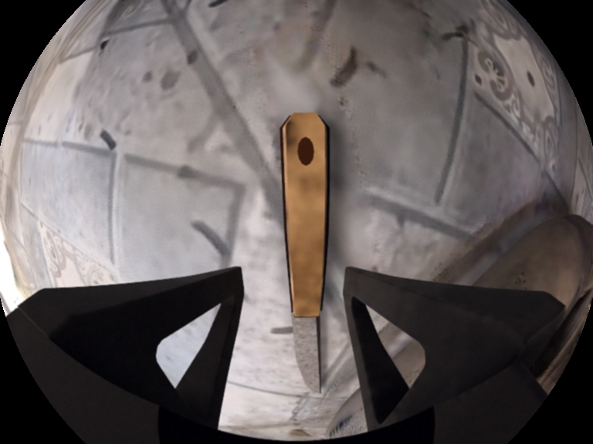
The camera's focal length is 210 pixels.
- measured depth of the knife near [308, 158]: 8.3 centimetres.
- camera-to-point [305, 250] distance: 9.4 centimetres.
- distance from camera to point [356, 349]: 6.5 centimetres.
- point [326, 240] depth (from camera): 9.8 centimetres.
